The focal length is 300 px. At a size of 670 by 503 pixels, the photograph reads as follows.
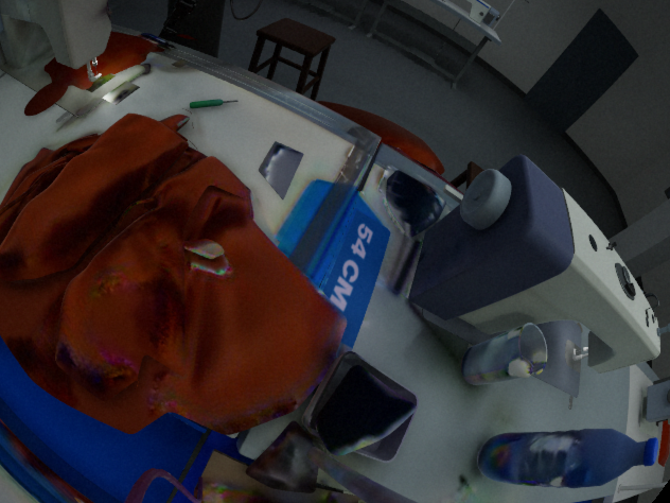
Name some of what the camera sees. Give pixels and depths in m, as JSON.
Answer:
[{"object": "white sewing machine", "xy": [58, 28], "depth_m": 0.209}, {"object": "blue plastic bottle", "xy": [516, 465], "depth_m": 0.257}, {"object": "black cloth", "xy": [342, 431], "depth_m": 0.256}, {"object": "transparent beaker", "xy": [529, 347], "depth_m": 0.336}, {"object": "orange fabric", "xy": [94, 194], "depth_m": 0.236}]

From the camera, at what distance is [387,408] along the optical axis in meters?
0.276

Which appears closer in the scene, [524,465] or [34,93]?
[524,465]

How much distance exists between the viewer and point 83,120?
1.075 ft

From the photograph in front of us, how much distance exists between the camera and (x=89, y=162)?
0.781 ft

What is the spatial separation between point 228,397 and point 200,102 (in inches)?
17.09

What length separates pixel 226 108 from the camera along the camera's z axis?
43.5 centimetres

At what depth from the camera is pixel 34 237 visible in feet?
0.594

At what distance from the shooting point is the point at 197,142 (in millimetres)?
389

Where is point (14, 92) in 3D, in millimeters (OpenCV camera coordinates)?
(-657, -319, 279)

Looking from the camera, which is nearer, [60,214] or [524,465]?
[60,214]

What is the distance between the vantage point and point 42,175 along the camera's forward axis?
0.738ft

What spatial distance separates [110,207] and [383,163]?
0.425 meters

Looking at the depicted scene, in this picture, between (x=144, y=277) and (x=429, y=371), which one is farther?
(x=429, y=371)

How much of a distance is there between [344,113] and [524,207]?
730 millimetres

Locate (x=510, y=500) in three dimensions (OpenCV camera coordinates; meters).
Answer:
(0.305, 0.423, 0.316)

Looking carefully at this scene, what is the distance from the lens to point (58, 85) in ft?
1.045

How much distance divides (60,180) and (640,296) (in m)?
0.817
